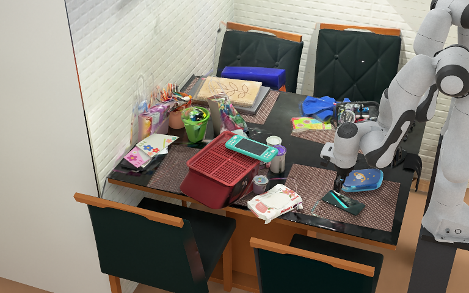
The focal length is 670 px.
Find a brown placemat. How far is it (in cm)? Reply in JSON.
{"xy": [382, 210], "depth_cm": 260.2}
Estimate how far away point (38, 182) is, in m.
2.864
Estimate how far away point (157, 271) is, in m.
2.701
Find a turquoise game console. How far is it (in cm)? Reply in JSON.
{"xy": [259, 148], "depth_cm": 267.9}
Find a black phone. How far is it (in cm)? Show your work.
Position in the image: (347, 206)
Edges: (325, 194), (361, 210)
Span in pixels = sqrt((361 - 325)^2 + (210 - 194)^2) = 39 px
True span: about 16.1 cm
Distance from the camera = focal length * true span / span in pixels = 670 * 16.1 / 39 = 276.6 cm
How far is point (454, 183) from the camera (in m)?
2.339
